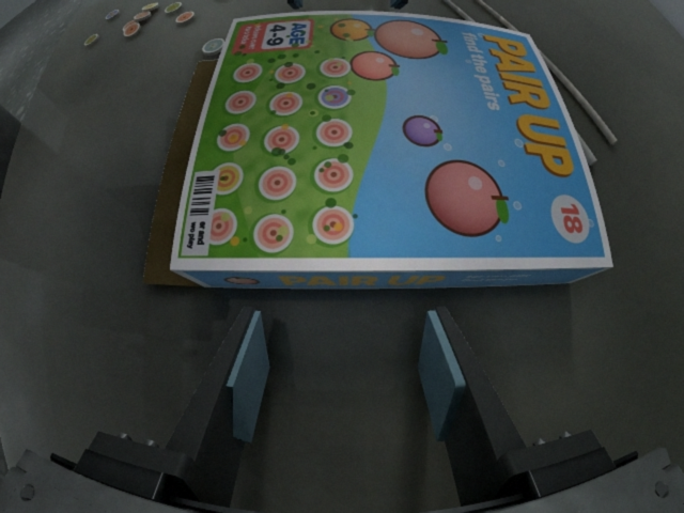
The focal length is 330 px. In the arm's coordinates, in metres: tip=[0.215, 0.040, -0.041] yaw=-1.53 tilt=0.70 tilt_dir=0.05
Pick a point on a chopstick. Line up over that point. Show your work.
Chopstick: pixel (577, 93)
Spot straight below the gripper: (344, 342)
Error right in the image: about 0.171 m
Error up in the image: about 0.160 m
Image right, in the arm's axes = (cos(yaw), sin(yaw)) = (cos(-1.53), sin(-1.53)) = (0.041, -0.999)
Image up, in the arm's axes = (-sin(yaw), cos(yaw)) = (0.999, 0.041)
Move = error right * image right + error up * image up = 0.171 * (0.041, -0.999) + 0.160 * (0.999, 0.041) = (0.167, -0.164) m
New position = tip + move = (0.215, 0.040) + (0.167, -0.164) = (0.382, -0.124) m
Distance to move = sqrt(0.167^2 + (-0.164)^2) = 0.234 m
Lined up before the move (within 0.02 m)? 0.234 >= 0.02, so no
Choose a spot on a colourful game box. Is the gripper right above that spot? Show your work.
Colourful game box: pixel (377, 137)
Spot straight below the gripper: (344, 342)
Error right in the image: about 0.013 m
Error up in the image: about 0.078 m
Image right, in the arm's axes = (cos(yaw), sin(yaw)) = (cos(-1.53), sin(-1.53)) = (0.041, -0.999)
Image up, in the arm's axes = (-sin(yaw), cos(yaw)) = (0.999, 0.041)
Move = error right * image right + error up * image up = 0.013 * (0.041, -0.999) + 0.078 * (0.999, 0.041) = (0.078, -0.010) m
New position = tip + move = (0.215, 0.040) + (0.078, -0.010) = (0.293, 0.030) m
Distance to move = sqrt(0.078^2 + (-0.010)^2) = 0.079 m
Lined up (within 0.02 m)? 0.079 >= 0.02, so no
